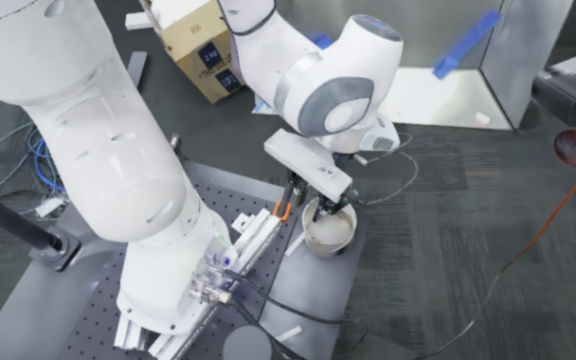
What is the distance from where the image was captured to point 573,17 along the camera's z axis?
2.046 meters

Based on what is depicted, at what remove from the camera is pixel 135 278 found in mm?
652

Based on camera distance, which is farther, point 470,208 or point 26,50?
point 470,208

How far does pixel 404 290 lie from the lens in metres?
1.493

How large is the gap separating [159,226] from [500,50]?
162.6 centimetres

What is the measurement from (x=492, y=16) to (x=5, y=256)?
79.91 inches

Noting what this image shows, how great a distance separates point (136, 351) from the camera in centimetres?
73.2

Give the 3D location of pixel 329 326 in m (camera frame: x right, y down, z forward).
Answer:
(0.070, 0.250, 0.738)

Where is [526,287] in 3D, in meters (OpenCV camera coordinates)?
(0.812, 0.367, 1.473)

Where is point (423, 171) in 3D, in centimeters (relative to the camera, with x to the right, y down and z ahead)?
(53.1, -3.1, 170.8)

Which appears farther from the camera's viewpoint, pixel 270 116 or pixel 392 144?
pixel 270 116

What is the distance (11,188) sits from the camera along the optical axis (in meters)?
1.789

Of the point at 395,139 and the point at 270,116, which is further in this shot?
the point at 270,116

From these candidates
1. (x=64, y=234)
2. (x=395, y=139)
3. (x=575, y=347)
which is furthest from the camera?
(x=575, y=347)

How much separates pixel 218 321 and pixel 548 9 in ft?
4.753

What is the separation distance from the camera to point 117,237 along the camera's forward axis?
408 mm

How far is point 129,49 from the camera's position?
2.125 m

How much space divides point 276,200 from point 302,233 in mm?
90

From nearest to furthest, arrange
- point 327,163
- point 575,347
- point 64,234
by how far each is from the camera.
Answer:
point 327,163 < point 64,234 < point 575,347

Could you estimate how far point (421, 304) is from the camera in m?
1.467

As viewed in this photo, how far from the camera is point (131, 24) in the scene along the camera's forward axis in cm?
216.2

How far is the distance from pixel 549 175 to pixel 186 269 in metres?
1.550

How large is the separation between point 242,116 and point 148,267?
1316mm
